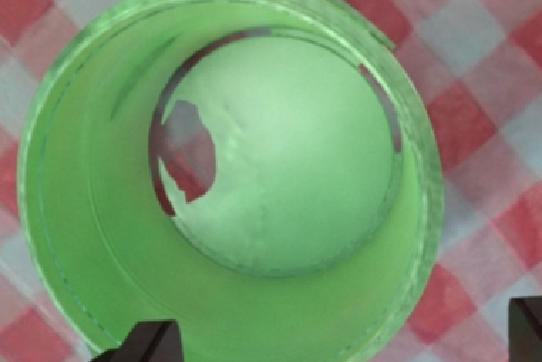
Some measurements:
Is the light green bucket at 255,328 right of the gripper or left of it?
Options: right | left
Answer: left
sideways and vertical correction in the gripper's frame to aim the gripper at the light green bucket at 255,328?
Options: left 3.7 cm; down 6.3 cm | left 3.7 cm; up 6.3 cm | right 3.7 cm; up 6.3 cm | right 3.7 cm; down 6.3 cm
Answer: left 3.7 cm; down 6.3 cm
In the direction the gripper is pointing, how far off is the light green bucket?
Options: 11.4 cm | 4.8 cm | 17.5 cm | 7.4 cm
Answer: 17.5 cm
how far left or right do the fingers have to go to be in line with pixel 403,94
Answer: Right 2.0 cm.
